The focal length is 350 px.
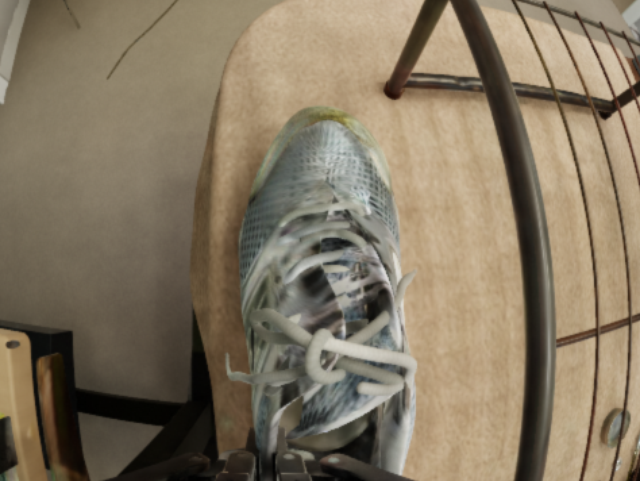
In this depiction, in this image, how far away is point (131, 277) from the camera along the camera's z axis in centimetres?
97.0

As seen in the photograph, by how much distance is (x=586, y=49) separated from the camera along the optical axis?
33.4cm

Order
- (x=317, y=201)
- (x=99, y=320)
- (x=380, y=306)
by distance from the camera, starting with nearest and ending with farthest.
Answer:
(x=380, y=306)
(x=317, y=201)
(x=99, y=320)

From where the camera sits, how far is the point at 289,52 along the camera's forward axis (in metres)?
0.285

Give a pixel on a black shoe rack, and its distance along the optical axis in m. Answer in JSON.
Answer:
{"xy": [535, 265], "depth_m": 0.126}

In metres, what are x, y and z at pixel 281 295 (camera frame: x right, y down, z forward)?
(-0.017, 0.025, 0.160)

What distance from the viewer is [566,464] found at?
0.255 m

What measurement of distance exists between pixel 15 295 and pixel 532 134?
146.2 centimetres

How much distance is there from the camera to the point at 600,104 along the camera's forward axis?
29.1 cm

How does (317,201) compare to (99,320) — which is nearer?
(317,201)

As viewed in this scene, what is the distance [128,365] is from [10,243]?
660 mm

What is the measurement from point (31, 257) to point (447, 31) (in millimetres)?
1330

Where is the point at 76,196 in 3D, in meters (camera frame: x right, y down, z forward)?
(-0.816, -0.150, 0.982)

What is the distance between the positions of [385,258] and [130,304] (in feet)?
3.351

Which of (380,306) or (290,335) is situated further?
(380,306)

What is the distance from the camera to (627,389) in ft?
0.413

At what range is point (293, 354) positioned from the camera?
0.429 ft

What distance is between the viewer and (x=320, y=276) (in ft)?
0.498
